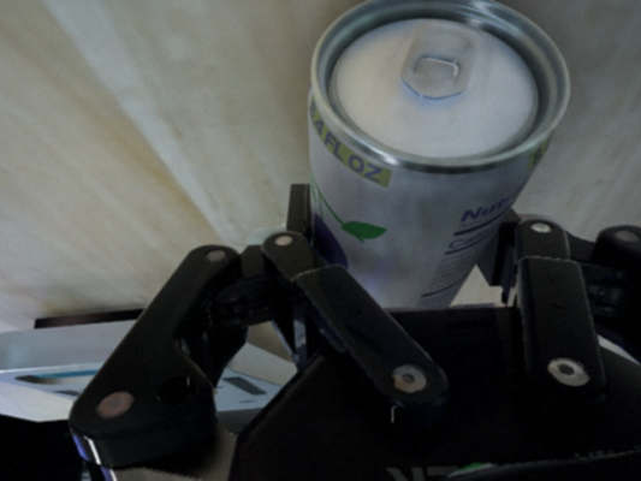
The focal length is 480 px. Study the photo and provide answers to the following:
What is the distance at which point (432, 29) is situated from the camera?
0.355 ft

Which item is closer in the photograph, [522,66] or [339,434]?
[339,434]

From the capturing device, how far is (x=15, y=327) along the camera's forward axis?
303 millimetres

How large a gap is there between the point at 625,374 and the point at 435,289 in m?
0.053

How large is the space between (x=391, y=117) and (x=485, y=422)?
0.058m

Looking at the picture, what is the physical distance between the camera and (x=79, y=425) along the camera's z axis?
7.5 centimetres

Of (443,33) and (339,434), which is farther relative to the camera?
(443,33)

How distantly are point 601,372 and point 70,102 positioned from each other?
150mm

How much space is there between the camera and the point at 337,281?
0.332ft

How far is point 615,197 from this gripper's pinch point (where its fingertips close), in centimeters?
11.0

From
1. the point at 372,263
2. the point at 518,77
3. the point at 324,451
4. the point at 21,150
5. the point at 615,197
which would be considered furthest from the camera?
the point at 615,197

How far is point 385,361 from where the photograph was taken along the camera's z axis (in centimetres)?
8.1

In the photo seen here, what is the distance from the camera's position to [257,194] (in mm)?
191

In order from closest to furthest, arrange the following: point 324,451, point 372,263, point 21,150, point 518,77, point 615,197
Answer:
point 324,451, point 518,77, point 372,263, point 21,150, point 615,197

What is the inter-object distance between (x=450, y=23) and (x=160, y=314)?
91mm

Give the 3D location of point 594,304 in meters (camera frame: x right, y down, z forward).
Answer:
(0.070, 0.016, 0.127)

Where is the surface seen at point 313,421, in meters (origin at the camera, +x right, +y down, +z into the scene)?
(-0.001, 0.030, 0.079)

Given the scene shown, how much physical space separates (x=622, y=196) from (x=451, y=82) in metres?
0.152

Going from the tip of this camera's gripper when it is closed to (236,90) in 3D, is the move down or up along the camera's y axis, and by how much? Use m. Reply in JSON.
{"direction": "up", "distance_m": 0.030}

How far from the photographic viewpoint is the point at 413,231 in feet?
0.345

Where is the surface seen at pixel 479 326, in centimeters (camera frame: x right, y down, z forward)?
(3.2, 1.7, 9.9)

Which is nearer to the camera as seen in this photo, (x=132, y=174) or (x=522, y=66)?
(x=522, y=66)

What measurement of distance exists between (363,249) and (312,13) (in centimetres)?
6.2

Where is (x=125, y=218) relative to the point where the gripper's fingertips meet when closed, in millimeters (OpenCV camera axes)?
(-105, 5, 26)

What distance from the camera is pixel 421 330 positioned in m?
0.098

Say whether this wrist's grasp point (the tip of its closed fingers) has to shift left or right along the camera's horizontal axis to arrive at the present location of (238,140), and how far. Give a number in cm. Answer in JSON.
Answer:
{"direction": "left", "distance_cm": 5.1}

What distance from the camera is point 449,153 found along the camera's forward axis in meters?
0.093
